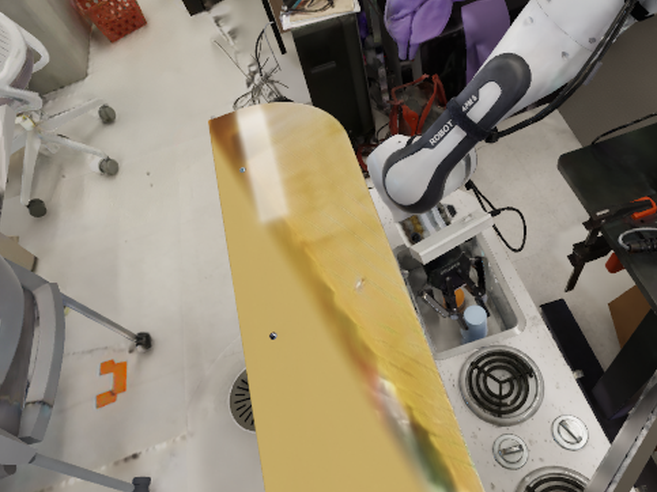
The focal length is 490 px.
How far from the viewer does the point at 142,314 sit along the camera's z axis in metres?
1.76

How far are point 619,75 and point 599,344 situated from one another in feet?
3.58

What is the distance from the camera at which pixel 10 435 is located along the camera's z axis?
40.21 inches

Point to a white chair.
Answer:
(3, 64)

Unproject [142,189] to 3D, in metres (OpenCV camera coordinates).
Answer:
(-0.785, -0.236, 2.111)

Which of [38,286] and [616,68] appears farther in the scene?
[616,68]

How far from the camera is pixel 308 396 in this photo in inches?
16.72

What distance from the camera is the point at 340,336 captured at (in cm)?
44.7

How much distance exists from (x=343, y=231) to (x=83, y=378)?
151.2cm

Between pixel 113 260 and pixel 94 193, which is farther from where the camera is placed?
pixel 94 193

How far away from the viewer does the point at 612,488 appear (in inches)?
13.76

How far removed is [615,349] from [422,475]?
1.18m

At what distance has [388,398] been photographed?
40.6 cm

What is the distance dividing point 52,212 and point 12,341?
1297mm

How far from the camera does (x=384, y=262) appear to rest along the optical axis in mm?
478

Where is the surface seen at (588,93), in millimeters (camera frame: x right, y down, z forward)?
(970, -569, 1798)

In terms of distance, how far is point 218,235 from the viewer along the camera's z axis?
1870mm

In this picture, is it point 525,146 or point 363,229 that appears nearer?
point 363,229
